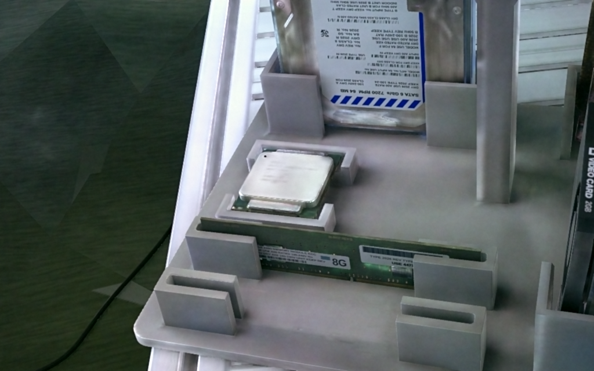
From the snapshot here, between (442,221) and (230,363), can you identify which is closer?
(230,363)

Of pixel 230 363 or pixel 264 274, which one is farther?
pixel 264 274

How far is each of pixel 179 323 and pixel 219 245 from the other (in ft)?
0.135

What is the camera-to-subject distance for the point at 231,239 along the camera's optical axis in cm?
42.0

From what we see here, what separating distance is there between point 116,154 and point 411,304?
170.3 centimetres

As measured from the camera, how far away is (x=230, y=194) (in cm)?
46.5

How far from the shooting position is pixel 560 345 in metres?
0.348

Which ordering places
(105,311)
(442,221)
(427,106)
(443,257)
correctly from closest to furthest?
(443,257), (442,221), (427,106), (105,311)

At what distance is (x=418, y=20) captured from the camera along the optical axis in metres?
0.457

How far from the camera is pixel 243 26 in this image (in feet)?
2.131

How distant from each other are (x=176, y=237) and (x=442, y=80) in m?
0.165

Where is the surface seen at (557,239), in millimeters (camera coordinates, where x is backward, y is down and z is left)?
(-427, 26, -125)

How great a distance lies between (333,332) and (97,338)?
1.245m

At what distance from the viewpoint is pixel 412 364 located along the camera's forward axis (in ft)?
1.246

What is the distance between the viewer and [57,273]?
1.719 meters

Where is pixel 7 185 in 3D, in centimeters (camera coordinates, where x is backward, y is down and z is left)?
(-196.7, 0.1, 64.0)

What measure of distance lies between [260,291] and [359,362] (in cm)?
6.6

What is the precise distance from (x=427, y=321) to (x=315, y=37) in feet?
0.605

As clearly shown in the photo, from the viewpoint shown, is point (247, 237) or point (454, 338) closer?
point (454, 338)

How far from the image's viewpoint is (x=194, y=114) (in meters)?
0.566

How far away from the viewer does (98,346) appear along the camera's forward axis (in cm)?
155.6

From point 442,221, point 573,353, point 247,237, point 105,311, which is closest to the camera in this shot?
point 573,353

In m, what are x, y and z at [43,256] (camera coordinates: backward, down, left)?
(-1.763, 0.141, 0.503)
